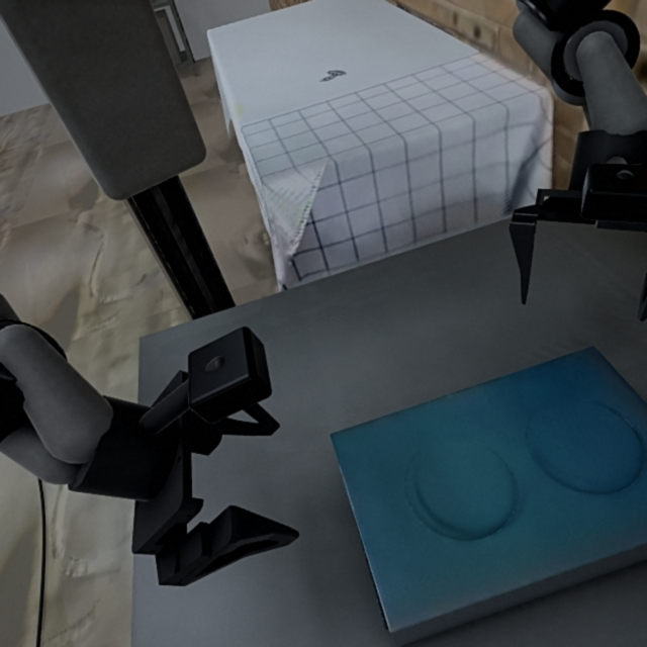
the teal drawer box at 573,440 z distance from camera: 362 mm.
distance camera to the spot at pixel 476,480: 355 mm.
depth at the spot at pixel 127,82: 621 mm.
line length the spot at pixel 517,413 to the teal drawer box at 573,440: 44 mm.
